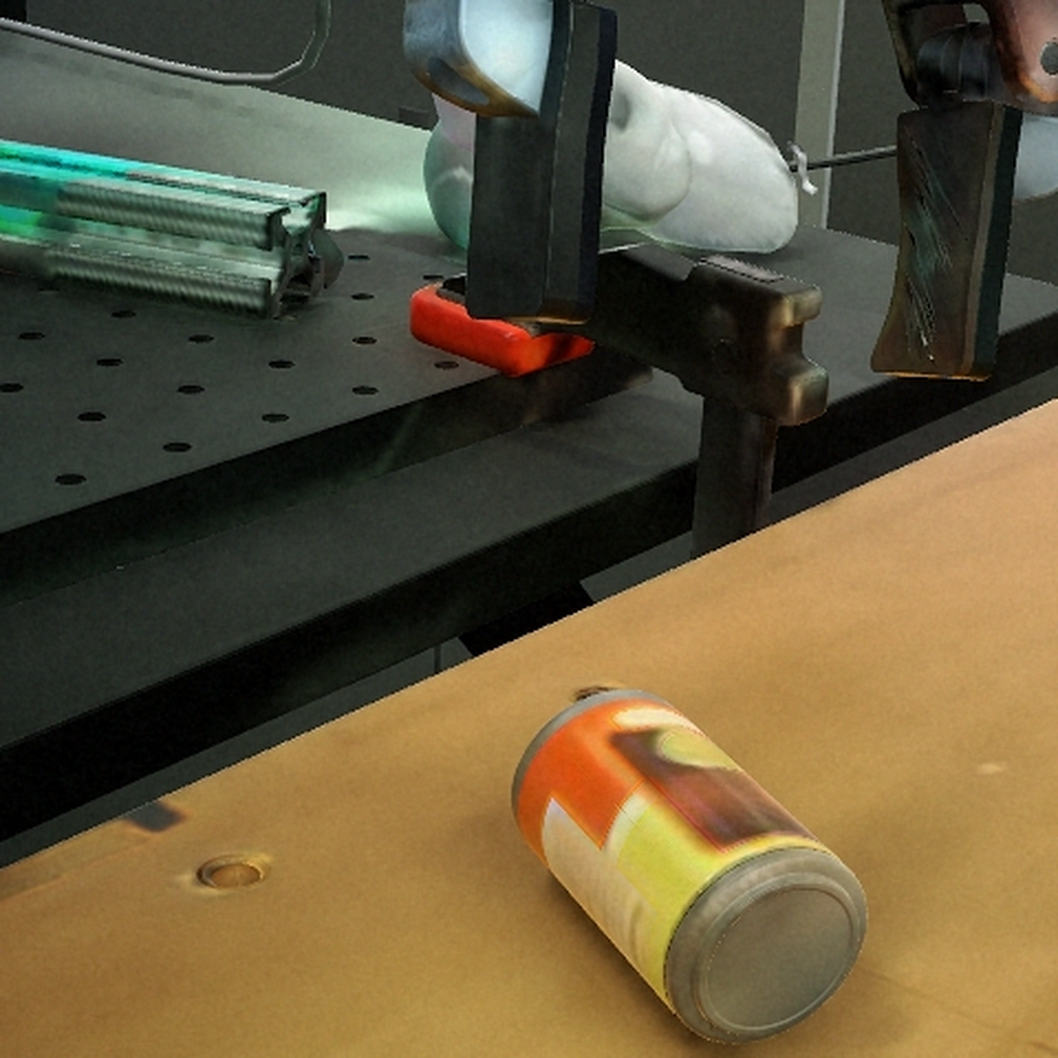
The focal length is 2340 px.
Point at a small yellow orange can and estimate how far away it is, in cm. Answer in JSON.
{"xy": [713, 876], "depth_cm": 29.0}
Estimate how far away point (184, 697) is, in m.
0.395
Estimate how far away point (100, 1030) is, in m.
0.293
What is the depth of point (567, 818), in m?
0.314
